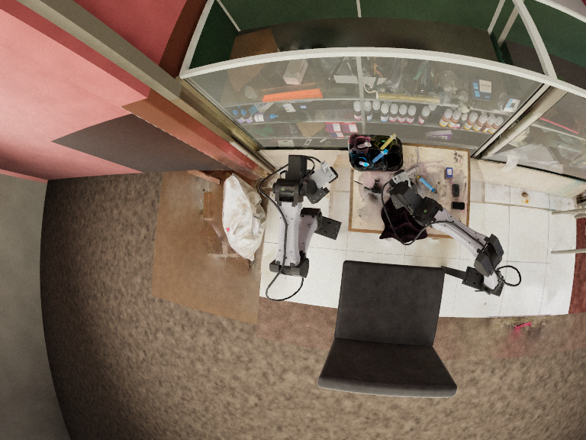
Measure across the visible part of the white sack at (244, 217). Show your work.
Real span: about 30.1 cm
Edges: (222, 216), (266, 218)
Apparent span = sqrt((266 - 222)^2 + (218 - 216)^2) = 44 px
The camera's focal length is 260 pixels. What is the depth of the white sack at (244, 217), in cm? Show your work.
Distance from the camera = focal length * real span / apparent span = 260 * 30.1 / 44 = 177.9 cm
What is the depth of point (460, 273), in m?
1.180
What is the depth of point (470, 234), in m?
0.639
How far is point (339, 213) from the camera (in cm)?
179.0
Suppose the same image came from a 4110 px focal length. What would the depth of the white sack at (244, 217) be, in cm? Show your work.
Distance from the camera = focal length * real span / apparent span = 4110 * 30.1 / 44 = 2811.6 cm
